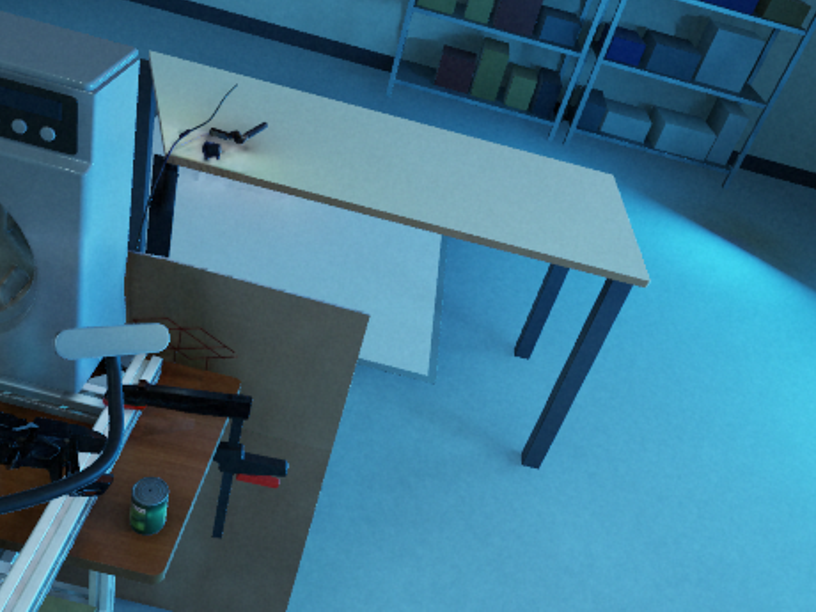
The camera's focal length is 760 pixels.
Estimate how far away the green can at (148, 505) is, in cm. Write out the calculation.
Actual size ≈ 7.2 cm
Endpoints: (146, 535), (151, 477)
Size in pixels = sqrt((151 - 146)^2 + (535 - 477)^2) = 58 px
Distance from the camera = focal length * actual size / size in pixels = 760 * 7.2 / 58 = 94.3 cm
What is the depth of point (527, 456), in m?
2.243
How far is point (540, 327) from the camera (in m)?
2.622
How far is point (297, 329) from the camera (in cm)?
119.3
